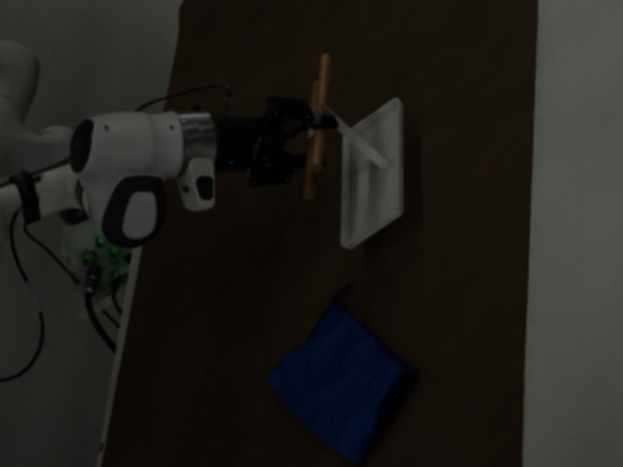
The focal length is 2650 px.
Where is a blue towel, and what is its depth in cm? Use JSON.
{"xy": [329, 390], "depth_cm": 345.2}
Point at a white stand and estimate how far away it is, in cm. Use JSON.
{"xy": [382, 175], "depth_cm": 361.0}
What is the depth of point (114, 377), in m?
3.893
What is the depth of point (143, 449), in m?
3.707
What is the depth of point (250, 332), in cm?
369.7
